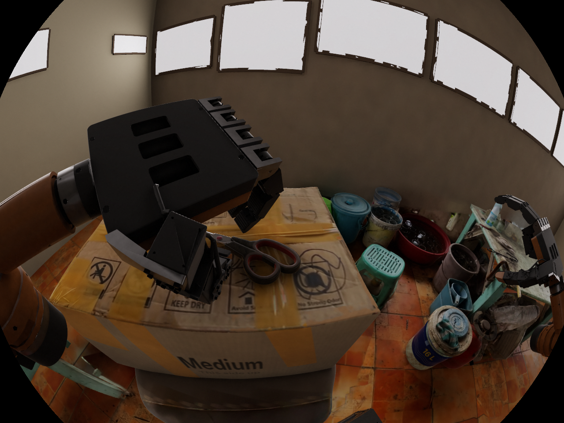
Operator: Depth comparison between the yellow bucket near (x=386, y=235) and the green plastic stool near (x=380, y=296): which is farther?
Robot: The yellow bucket
Operator: What's the range from the camera to the surface at (x=187, y=181)?
Robot: 13 centimeters
Operator: Hey, which is nearer the camera, the translucent pail near (x=383, y=195) or the surface at (x=108, y=209)?
Robot: The surface at (x=108, y=209)
Operator: Report the depth value at the red basin near (x=409, y=252).
Robot: 150 centimeters
Operator: Of the two, the surface at (x=339, y=198) and the surface at (x=252, y=349), which one is farther back?
Robot: The surface at (x=339, y=198)
